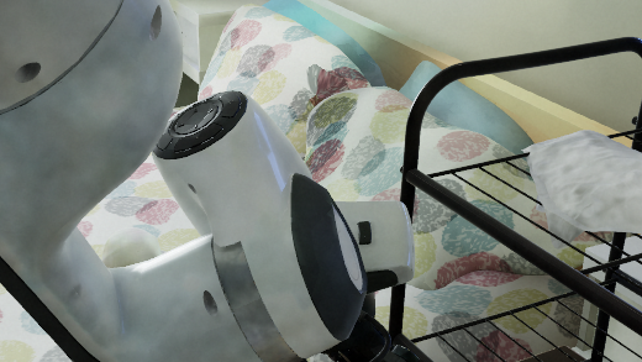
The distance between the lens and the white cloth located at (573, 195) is 0.773 meters.
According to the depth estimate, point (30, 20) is 0.307 meters from the camera.
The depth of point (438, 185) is 0.787 meters.
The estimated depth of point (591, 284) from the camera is 0.646 meters.
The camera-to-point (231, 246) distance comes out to 0.530 meters.
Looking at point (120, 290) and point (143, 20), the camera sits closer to point (143, 20).
